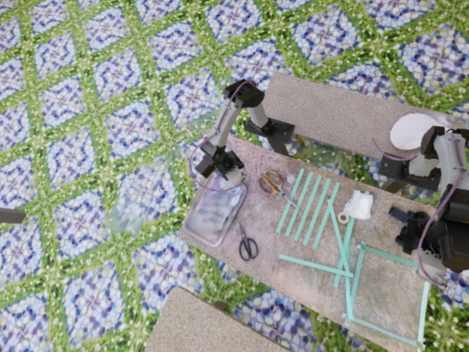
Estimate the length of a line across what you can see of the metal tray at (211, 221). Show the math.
Physical size: about 20.0 cm
Edge pixels: (195, 198), (233, 218)
Size in the image = sqrt((233 - 195)^2 + (218 - 198)^2) = 43 px
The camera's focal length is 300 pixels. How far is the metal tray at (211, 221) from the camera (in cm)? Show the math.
Distance = focal length * physical size / size in the image = 300 * 20.0 / 43 = 139.5 cm
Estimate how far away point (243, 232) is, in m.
1.311
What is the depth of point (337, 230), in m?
1.228
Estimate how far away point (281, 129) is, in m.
1.410
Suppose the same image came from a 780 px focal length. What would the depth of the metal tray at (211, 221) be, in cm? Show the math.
Distance = focal length * physical size / size in the image = 780 * 20.0 / 43 = 362.8 cm
